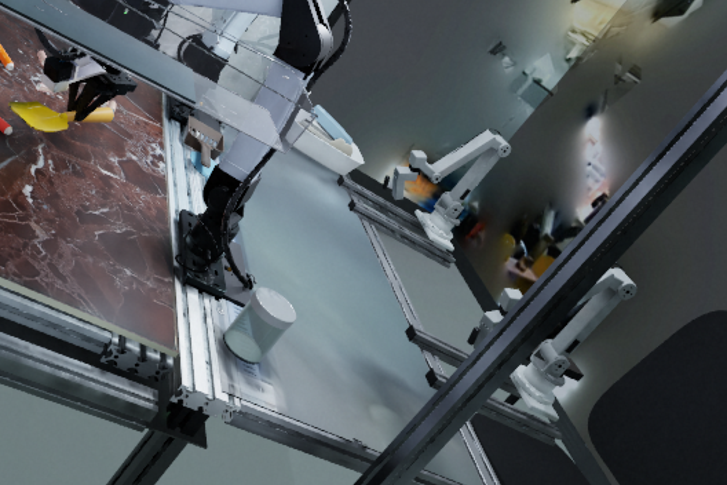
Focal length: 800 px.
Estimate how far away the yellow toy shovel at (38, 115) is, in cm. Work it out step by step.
Physical span ≈ 9.3 cm
Endpoints: (11, 108), (67, 124)
Span in the image = sqrt((67 - 11)^2 + (124 - 108)^2) = 58 px
Depth = focal length * physical span / span in the image = 800 * 9.3 / 58 = 128.3 cm
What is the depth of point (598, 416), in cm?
232.7
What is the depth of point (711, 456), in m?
2.070
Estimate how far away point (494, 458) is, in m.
2.046
